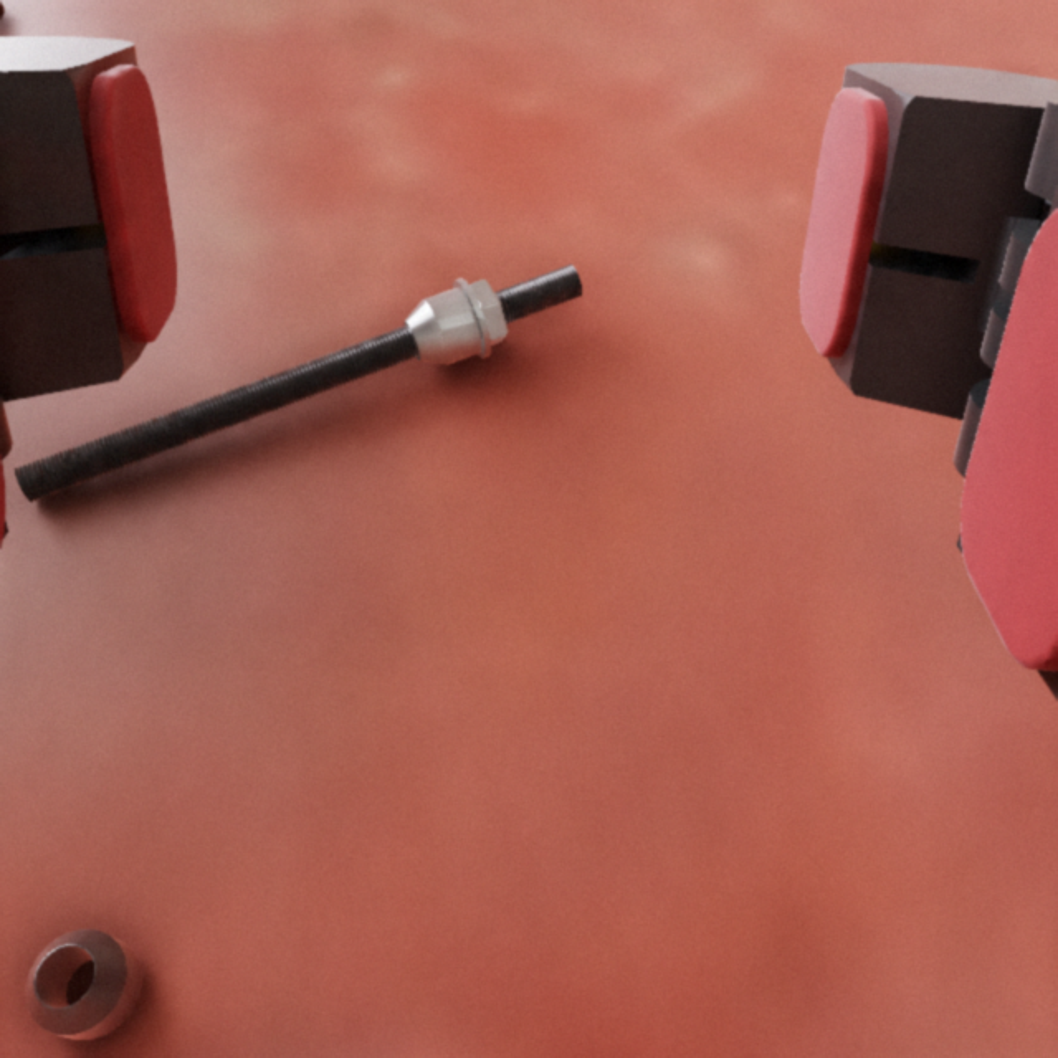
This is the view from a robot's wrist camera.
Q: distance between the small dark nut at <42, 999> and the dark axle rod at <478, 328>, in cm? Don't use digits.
Sixteen centimetres
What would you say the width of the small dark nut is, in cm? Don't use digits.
Two centimetres
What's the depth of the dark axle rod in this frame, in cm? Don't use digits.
Twenty-four centimetres
